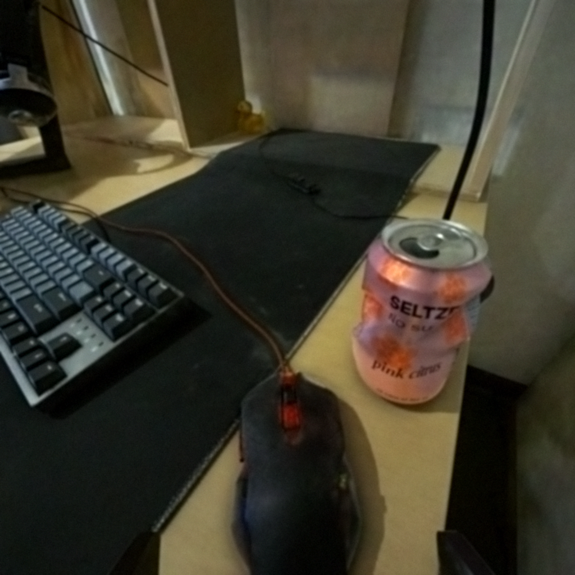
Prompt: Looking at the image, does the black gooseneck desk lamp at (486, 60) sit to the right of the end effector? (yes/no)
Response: yes

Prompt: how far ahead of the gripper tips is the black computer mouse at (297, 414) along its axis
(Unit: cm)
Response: 8.1 centimetres

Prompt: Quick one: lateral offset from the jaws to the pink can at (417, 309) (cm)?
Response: 6.4 centimetres right

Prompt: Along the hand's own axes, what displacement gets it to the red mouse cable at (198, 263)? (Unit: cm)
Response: 10.7 centimetres left, then 14.4 centimetres up, then 22.8 centimetres forward

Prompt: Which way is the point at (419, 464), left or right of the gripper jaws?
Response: right

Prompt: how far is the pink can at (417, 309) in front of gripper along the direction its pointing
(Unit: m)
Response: 0.041 metres

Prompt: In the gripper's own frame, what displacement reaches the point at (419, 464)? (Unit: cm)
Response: 8.0 centimetres right, then 1.4 centimetres down, then 8.7 centimetres forward

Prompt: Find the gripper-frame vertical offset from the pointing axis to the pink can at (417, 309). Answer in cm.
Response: 8.1 centimetres up

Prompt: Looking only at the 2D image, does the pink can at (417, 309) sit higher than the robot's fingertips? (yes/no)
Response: yes

